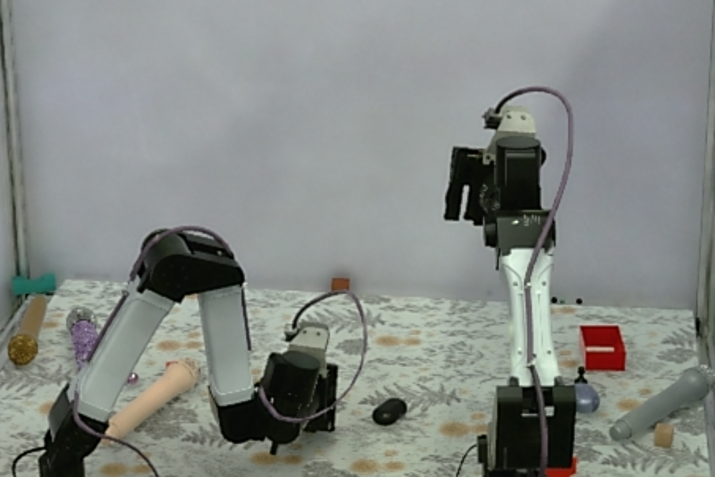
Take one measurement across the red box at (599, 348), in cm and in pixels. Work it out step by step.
Physical span ≈ 7.5 cm
Opposite edges: (579, 348), (624, 348)
Apparent span = 624 - 579 = 45 px
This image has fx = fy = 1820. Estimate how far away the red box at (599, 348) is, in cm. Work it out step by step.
Depth = focal length · physical span / apparent span = 1820 · 7.5 / 45 = 303.3 cm
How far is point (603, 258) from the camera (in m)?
3.118
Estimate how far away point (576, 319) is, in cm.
306.0
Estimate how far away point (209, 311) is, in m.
2.429
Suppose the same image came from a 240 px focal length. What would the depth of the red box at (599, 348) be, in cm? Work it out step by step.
Depth = focal length · physical span / apparent span = 240 · 7.5 / 45 = 40.0 cm
